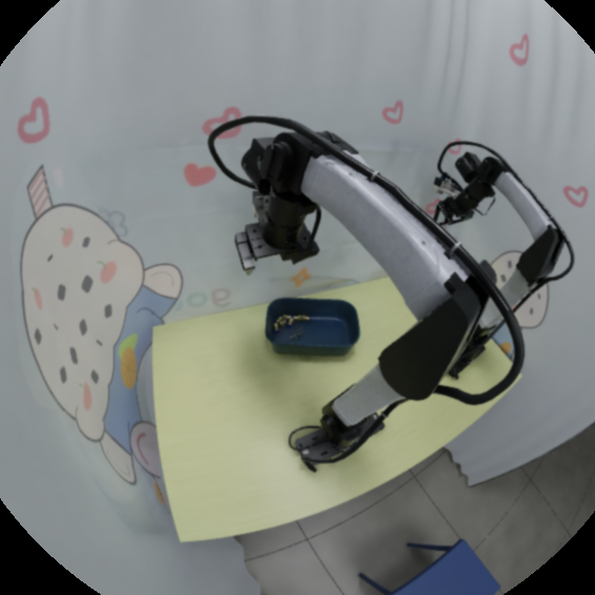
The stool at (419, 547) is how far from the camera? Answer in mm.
I'd estimate 613 millimeters.
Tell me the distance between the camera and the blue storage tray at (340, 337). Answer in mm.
Its depth is about 722 millimeters.
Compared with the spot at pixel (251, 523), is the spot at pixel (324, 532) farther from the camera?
yes
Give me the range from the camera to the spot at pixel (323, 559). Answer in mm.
About 693 millimeters from the camera.
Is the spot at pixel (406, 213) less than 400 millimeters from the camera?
yes
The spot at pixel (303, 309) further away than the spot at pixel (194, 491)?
yes
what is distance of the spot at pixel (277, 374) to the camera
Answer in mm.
Looks like 629 millimeters.
